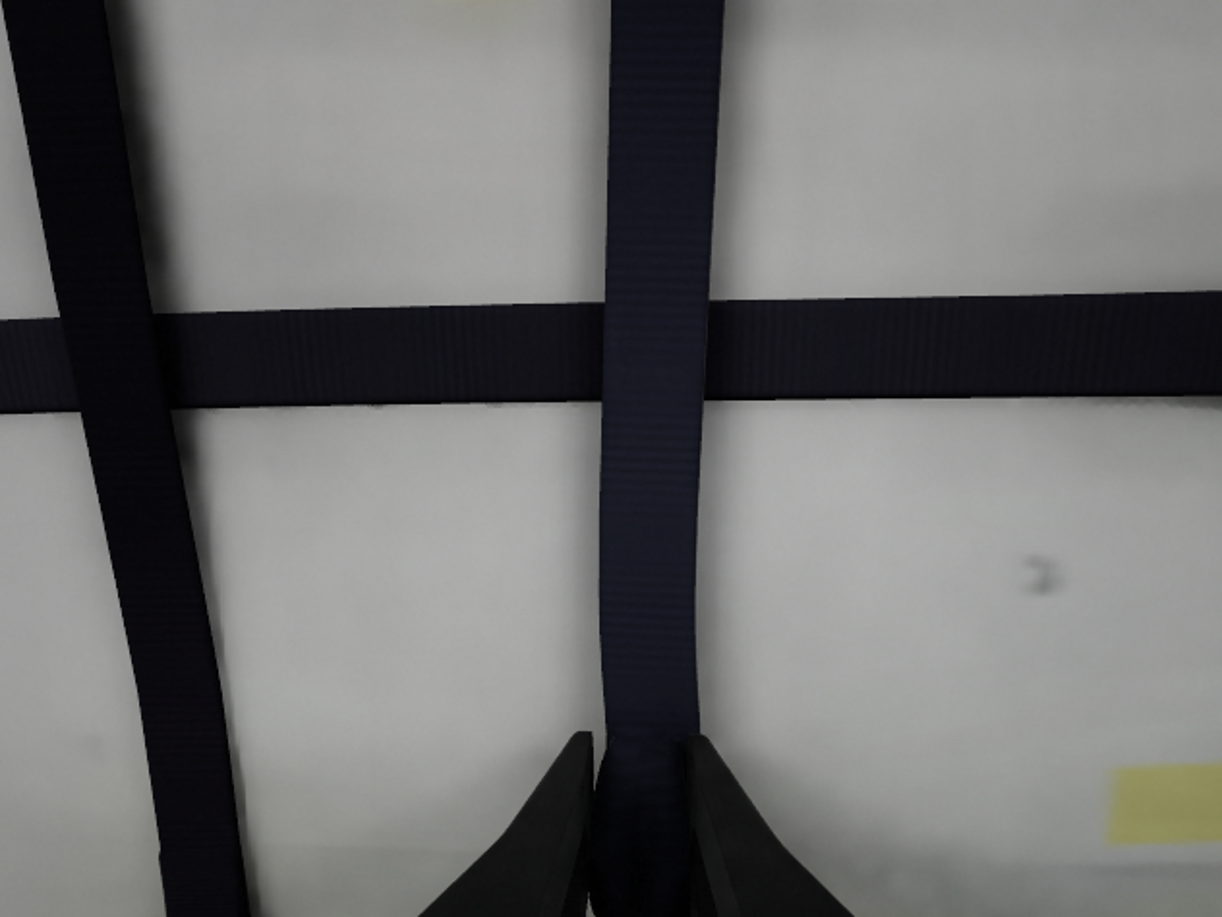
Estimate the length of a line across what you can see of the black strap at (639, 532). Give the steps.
Physical size: about 1.6 cm
Opposite edges: (599, 532), (697, 534)
Size in the image = sqrt((697 - 599)^2 + (534 - 532)^2) = 98 px
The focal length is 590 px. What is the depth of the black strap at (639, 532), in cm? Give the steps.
Distance from the camera = focal length * physical size / size in the image = 590 * 1.6 / 98 = 9.6 cm
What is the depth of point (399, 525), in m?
0.111
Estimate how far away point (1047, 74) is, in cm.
9.3
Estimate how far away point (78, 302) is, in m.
0.100
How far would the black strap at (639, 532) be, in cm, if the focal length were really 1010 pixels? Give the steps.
Distance from the camera = focal length * physical size / size in the image = 1010 * 1.6 / 98 = 16.5 cm
